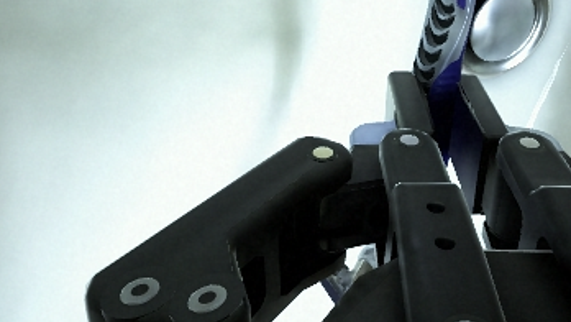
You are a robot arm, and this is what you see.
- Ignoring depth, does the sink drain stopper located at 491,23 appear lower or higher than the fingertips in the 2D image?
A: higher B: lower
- A
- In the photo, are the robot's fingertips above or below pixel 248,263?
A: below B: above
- B
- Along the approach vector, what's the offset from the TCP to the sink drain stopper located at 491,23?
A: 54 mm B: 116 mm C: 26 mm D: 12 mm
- B
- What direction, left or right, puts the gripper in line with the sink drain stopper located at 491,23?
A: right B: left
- A
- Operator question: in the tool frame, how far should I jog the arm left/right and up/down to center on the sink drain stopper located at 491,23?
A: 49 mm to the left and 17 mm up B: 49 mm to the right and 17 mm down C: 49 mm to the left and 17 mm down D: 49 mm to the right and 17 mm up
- B
